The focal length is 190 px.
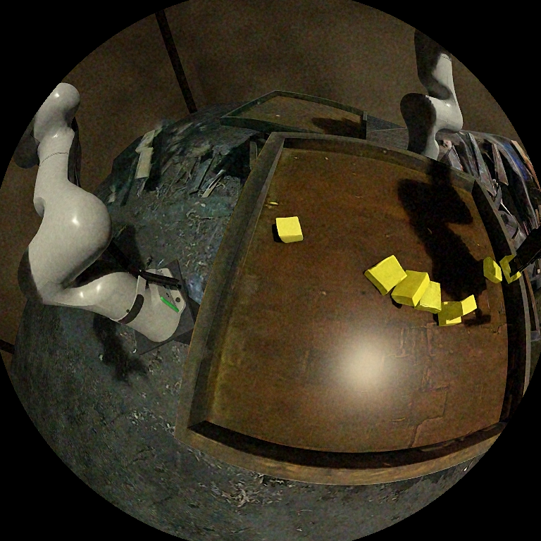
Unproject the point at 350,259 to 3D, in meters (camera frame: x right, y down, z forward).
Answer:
(0.117, -0.016, 0.268)

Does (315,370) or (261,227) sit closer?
(315,370)

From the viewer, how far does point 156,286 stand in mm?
420

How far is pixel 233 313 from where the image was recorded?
0.257 metres

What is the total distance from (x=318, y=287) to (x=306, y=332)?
0.063 meters

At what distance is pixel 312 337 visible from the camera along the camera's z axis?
0.756ft

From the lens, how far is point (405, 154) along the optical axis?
326 mm

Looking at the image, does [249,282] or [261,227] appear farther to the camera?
[261,227]

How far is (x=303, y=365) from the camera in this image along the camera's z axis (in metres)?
0.217

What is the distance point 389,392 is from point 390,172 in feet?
1.412

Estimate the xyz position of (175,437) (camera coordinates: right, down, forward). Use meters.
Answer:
(-0.113, 0.198, 0.151)

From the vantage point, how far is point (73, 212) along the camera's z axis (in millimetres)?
147

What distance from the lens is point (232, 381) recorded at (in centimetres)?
21.9

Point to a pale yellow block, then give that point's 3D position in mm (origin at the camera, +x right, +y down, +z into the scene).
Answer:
(443, 318), at (251, 69, 198)

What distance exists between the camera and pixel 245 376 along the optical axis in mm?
221

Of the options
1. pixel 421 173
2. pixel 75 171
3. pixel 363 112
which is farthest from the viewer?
pixel 363 112

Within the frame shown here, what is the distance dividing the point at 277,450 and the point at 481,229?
59.5 centimetres

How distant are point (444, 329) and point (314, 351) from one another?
0.688 ft
